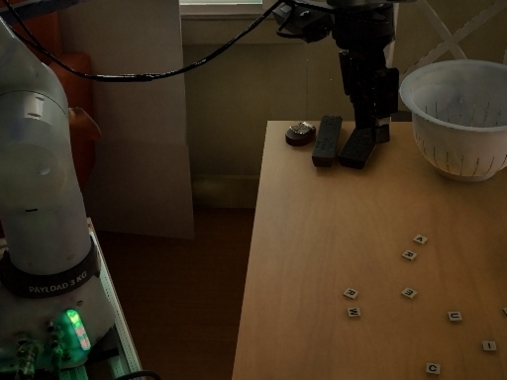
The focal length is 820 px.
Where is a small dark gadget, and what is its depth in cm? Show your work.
Location: (299, 134)
Opposite edges: (285, 134), (315, 134)
Apparent span = 315 - 285 = 30 px
Real span ≈ 6.3 cm
Distance = focal length × real span / apparent span = 820 × 6.3 / 30 = 172.2 cm
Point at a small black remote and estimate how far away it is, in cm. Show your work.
Location: (327, 144)
Opposite edges: (315, 138), (337, 143)
Apparent span = √((337 - 315)² + (143 - 138)²) = 23 px
Real span ≈ 4.5 cm
Distance = focal length × real span / apparent span = 820 × 4.5 / 23 = 160.4 cm
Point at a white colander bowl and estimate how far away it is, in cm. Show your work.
Location: (465, 75)
Opposite edges: (453, 60), (453, 179)
Apparent span = 179 - 60 = 119 px
Real span ≈ 23.8 cm
Distance = focal length × real span / apparent span = 820 × 23.8 / 119 = 164.0 cm
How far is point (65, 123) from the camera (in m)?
1.006
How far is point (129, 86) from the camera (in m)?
2.386
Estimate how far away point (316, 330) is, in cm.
125.1
